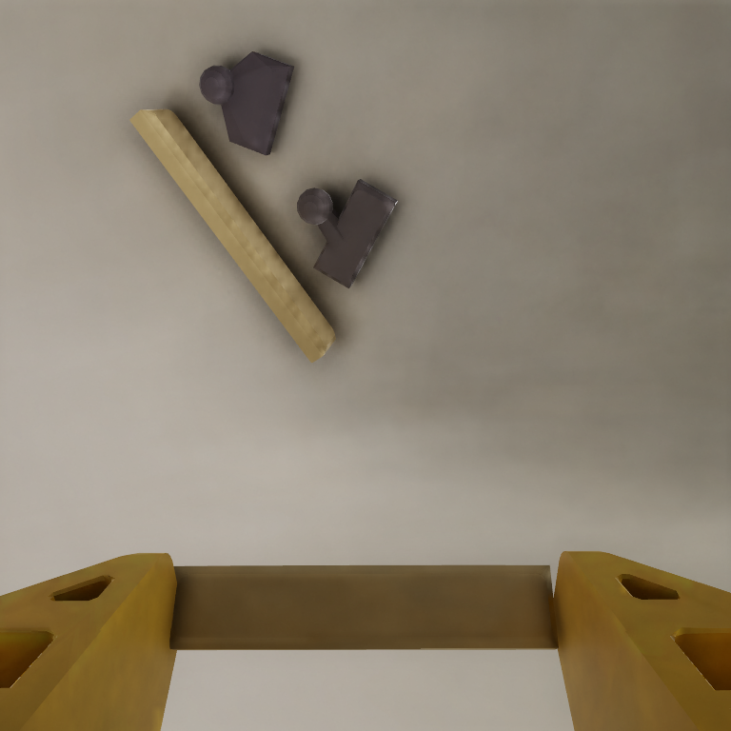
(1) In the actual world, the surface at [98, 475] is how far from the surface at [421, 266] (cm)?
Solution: 9
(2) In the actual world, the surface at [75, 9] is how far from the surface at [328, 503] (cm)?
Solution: 11
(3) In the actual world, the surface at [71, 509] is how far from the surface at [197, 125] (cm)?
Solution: 9
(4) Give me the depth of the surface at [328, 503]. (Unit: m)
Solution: 0.15
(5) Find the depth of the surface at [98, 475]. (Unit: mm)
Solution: 163
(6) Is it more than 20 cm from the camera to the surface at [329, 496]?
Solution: Nope.
